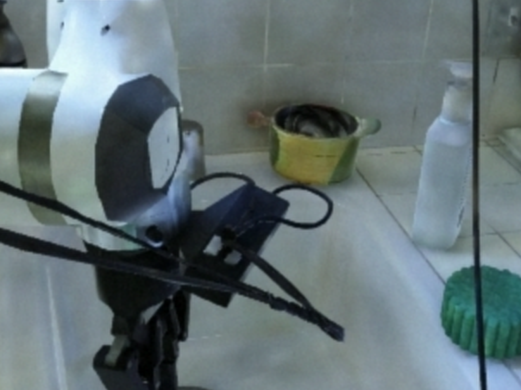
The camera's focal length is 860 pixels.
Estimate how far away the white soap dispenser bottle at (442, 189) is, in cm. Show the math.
Real span ≈ 14.2 cm
Edge pixels: (434, 248), (453, 122)
Apparent span = √((453 - 434)² + (248 - 122)²) = 127 px
Distance from the camera = focal length · real span / apparent span = 860 · 14.2 / 127 = 96.2 cm
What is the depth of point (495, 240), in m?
0.98
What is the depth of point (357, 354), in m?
1.04
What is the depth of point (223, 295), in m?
0.59
